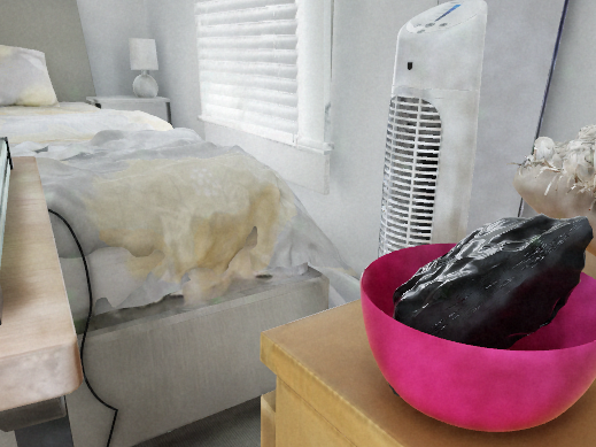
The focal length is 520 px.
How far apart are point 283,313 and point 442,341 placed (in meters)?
1.018

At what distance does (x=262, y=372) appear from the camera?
3.960ft

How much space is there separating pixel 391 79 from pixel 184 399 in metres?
0.983

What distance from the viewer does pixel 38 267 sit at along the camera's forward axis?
38.8 cm

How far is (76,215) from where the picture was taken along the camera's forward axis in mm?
956

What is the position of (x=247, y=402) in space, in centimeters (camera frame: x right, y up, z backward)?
(-13.9, -50.2, -143.8)

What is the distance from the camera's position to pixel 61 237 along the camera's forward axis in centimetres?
94.4

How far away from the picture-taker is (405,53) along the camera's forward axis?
72.4 cm

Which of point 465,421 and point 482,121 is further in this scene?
point 482,121

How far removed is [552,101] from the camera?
1.051m

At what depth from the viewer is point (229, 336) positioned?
1.129m

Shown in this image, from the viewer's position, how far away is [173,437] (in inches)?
51.89

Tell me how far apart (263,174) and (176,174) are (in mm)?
196

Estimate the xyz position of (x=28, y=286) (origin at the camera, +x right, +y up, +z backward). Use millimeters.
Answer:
(-177, -42, -355)

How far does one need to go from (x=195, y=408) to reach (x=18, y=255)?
0.815 m

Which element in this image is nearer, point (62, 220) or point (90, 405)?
point (62, 220)

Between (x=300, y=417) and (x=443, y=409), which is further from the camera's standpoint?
(x=300, y=417)
